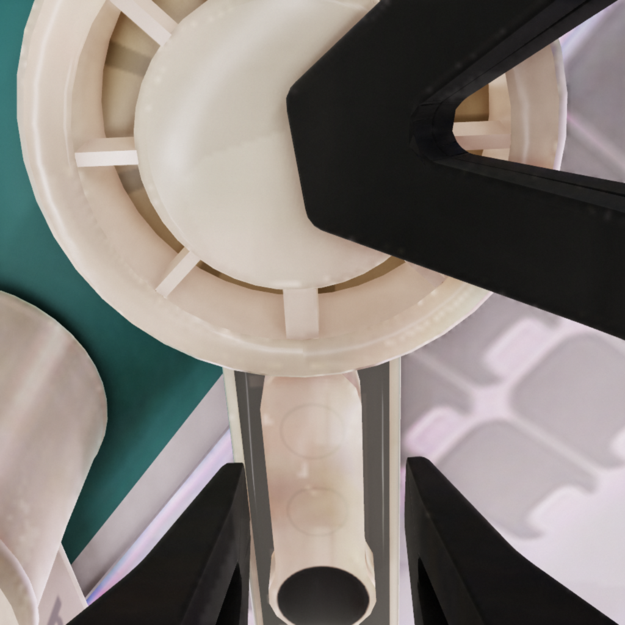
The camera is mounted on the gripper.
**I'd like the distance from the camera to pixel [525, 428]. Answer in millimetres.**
164 mm

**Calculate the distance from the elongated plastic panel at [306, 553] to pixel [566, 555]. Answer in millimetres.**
89 mm

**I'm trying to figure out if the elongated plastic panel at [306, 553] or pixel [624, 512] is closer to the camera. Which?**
the elongated plastic panel at [306, 553]

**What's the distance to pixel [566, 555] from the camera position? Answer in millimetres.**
182 mm

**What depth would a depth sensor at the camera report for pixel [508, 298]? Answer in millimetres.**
150 mm

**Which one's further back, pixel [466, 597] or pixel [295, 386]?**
pixel [295, 386]

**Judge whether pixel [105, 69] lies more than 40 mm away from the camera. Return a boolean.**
true

